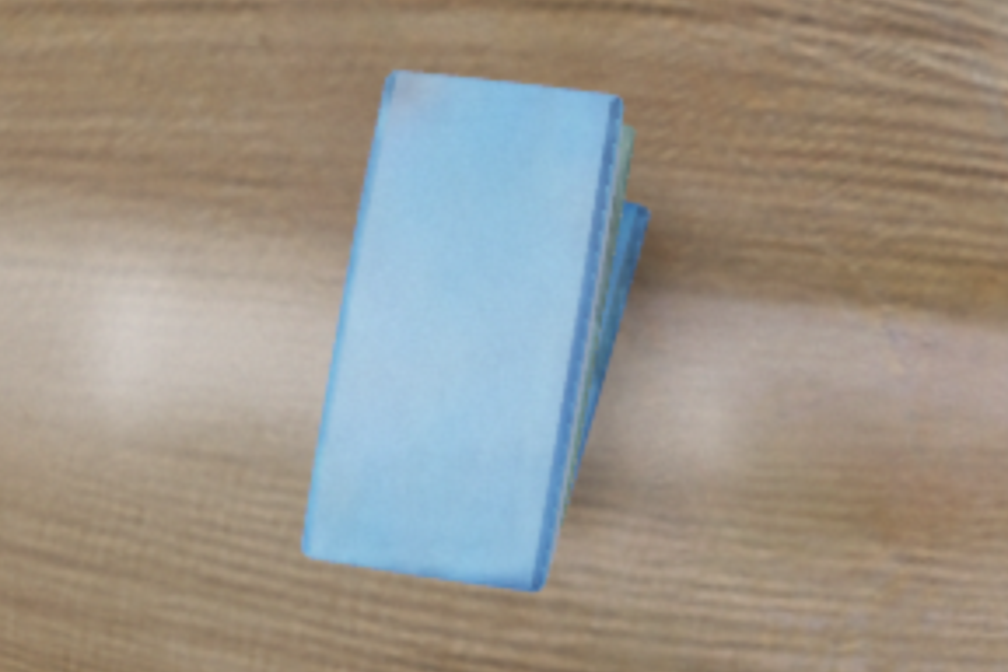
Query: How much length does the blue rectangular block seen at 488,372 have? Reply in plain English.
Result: The overall length of the blue rectangular block seen at 488,372 works out to 5.9 cm.
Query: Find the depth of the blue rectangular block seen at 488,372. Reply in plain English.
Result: The blue rectangular block seen at 488,372 has a depth from the camera of 11.0 cm.
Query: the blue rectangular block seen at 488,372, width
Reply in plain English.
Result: The width across the blue rectangular block seen at 488,372 works out to 2.9 cm.
